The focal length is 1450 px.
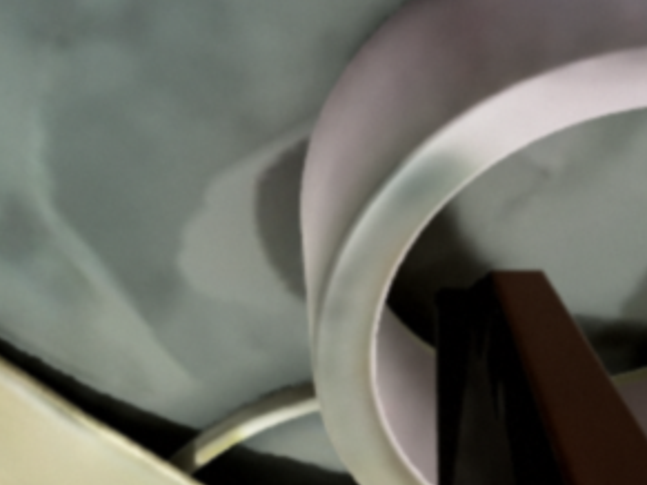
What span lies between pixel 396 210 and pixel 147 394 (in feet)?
0.320

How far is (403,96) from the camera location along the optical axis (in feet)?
0.699

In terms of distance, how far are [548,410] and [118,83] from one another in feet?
0.529

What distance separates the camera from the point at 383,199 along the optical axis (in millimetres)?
203

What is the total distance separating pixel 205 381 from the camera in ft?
0.926

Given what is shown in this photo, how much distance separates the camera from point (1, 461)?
0.279 meters

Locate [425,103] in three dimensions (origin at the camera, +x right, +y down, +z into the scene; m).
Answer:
(0.014, -0.020, 0.206)

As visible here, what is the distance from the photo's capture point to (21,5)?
0.232 m

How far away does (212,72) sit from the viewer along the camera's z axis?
24.2cm

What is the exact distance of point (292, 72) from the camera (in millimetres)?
243

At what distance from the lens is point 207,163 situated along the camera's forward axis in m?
0.252

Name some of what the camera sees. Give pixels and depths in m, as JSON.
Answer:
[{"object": "thin ring", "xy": [276, 403], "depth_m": 0.281}]

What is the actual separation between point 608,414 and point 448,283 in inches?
7.08

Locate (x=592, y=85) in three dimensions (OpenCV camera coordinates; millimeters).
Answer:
(36, -21, 195)
